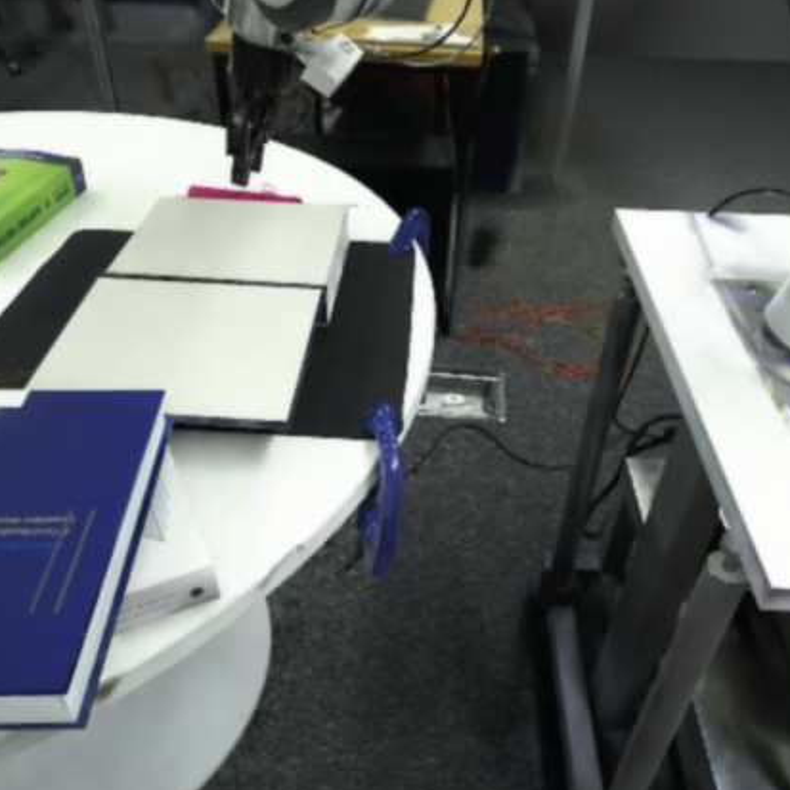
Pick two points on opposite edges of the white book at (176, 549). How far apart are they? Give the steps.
True span ≈ 5.5 cm
Endpoints: (140, 539), (212, 559)
Span in the image = √((212 − 140)² + (559 − 539)²) = 75 px
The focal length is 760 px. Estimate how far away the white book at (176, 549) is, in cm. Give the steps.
Distance = focal length × true span ÷ span in the image = 760 × 5.5 ÷ 75 = 55.7 cm
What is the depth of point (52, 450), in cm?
54.3
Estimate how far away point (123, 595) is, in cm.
49.4
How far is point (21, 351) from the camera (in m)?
0.764
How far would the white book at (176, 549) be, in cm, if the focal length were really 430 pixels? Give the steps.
Distance = focal length × true span ÷ span in the image = 430 × 5.5 ÷ 75 = 31.5 cm
